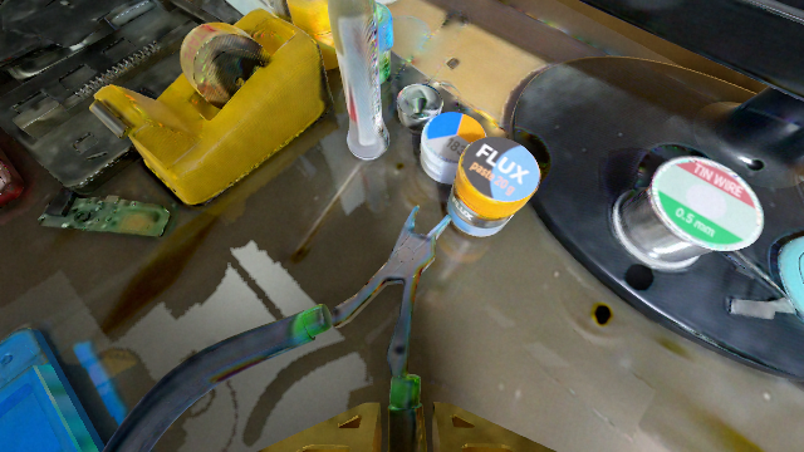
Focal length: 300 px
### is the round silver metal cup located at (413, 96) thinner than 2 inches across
Yes.

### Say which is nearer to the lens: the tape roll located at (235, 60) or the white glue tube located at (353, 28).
The white glue tube.

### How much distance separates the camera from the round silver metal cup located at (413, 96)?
Approximately 7.0 inches.

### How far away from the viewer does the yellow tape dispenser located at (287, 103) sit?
Approximately 6.6 inches.

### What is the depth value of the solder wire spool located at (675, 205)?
Approximately 4.8 inches.

